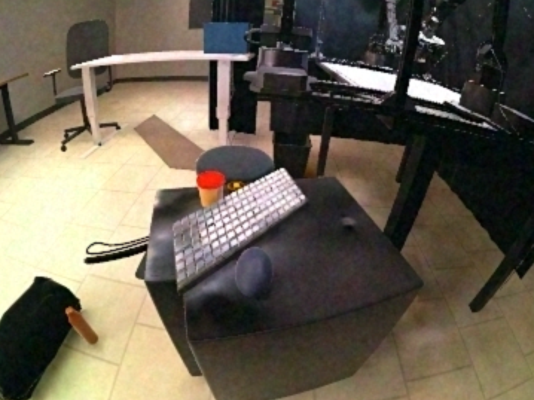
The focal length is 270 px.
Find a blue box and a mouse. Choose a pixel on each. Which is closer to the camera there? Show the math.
Blue box: pixel (220, 40), depth: about 174.9 cm
Mouse: pixel (259, 266), depth: about 41.3 cm
Depths: 41.3 < 174.9
Closer to the camera: mouse
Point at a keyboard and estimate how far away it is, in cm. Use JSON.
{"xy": [198, 238], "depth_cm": 46.6}
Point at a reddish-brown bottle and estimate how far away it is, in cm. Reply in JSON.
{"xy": [79, 326], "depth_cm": 59.5}
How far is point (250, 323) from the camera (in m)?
0.361
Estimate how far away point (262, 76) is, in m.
0.400
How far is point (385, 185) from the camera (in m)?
1.814
